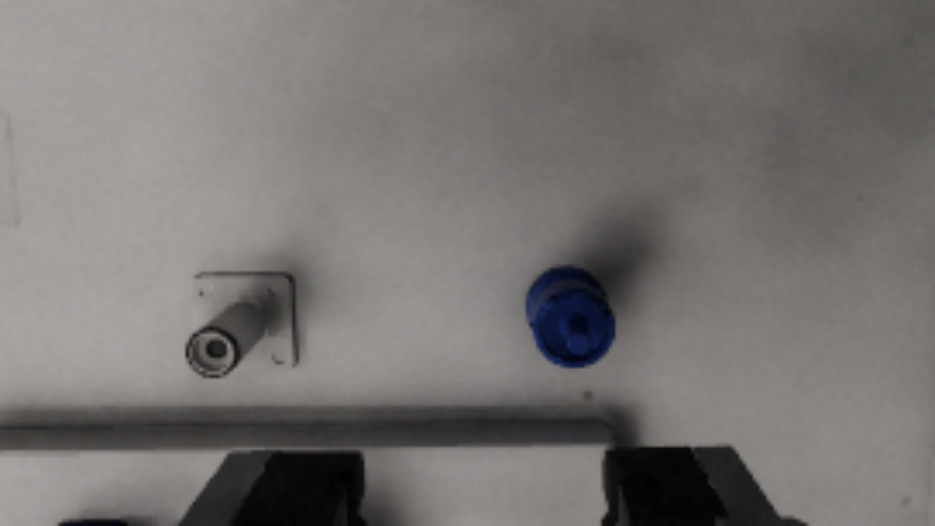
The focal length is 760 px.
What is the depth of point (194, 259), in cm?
13.5
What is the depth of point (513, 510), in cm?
13.5
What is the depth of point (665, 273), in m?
0.138
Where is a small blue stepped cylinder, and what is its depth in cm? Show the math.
Position in the image: (575, 328)
Edge pixels: (533, 329), (608, 304)
Size in the image = sqrt((608 - 533)**2 + (329 - 304)**2) = 79 px
Physical size ~ 1.3 cm
Depth = focal length * physical size / size in the image = 760 * 1.3 / 79 = 12.5 cm
